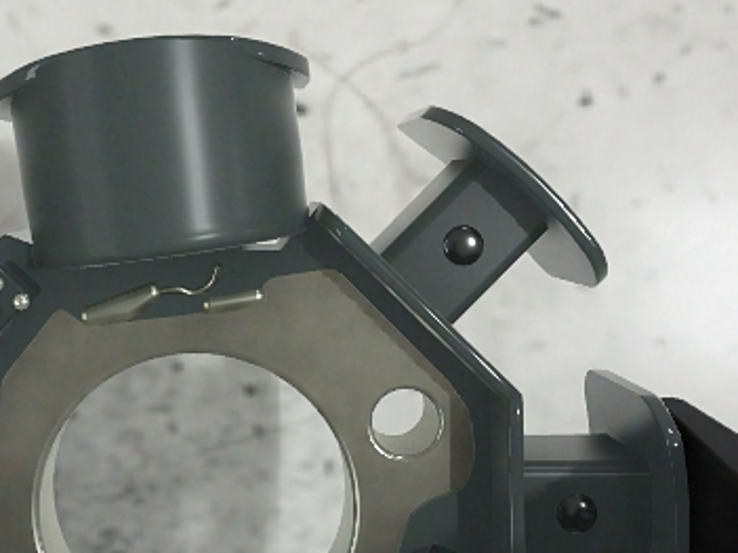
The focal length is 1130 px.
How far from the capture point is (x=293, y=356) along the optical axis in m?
0.10

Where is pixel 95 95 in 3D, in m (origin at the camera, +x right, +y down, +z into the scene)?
(-0.022, -0.015, 0.088)

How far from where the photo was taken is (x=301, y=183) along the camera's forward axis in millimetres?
101

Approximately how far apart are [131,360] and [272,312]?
1.4 cm

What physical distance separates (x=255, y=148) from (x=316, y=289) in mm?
16

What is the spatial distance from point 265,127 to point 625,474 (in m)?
0.04

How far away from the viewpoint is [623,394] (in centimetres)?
10.9

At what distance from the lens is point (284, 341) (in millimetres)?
103

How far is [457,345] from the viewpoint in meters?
0.10

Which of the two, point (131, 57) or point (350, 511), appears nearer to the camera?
point (131, 57)

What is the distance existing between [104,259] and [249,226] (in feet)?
0.04

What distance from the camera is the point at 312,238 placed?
0.10 metres

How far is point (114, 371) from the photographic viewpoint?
3.98 inches

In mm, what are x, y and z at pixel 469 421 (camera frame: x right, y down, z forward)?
(9, 13, 105)

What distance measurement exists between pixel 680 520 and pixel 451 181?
3.5cm

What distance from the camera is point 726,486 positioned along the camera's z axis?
0.09m

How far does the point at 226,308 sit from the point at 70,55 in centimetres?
2.7

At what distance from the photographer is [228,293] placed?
101 millimetres

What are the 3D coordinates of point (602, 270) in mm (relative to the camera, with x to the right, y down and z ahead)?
(20, -1, 100)
